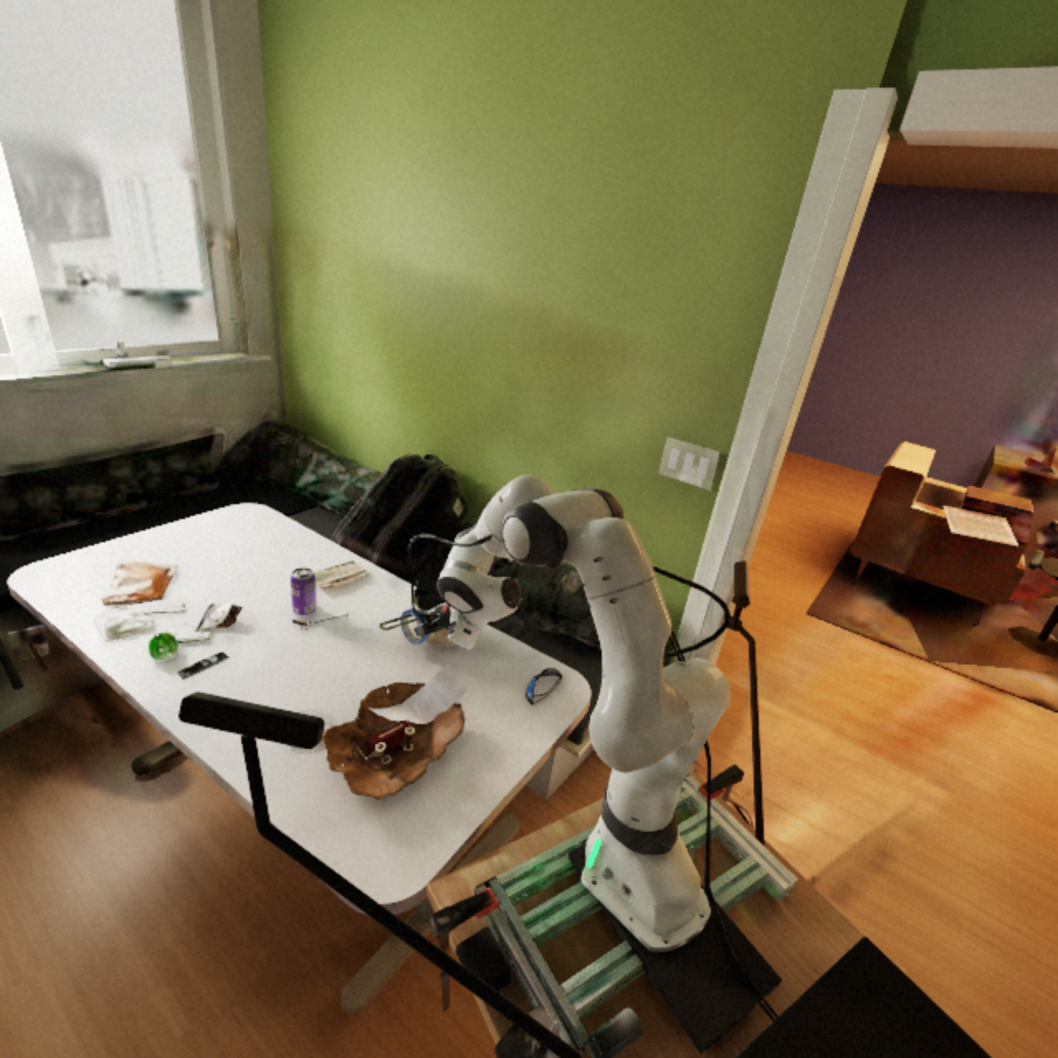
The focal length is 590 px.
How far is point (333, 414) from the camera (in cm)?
276.5
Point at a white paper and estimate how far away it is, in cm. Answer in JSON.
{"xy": [445, 680], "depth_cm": 133.7}
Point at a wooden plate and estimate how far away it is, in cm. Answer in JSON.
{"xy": [369, 776], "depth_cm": 114.9}
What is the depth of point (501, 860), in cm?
105.1
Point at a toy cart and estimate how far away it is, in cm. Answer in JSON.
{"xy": [386, 741], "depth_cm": 120.4}
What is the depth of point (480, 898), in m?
0.928
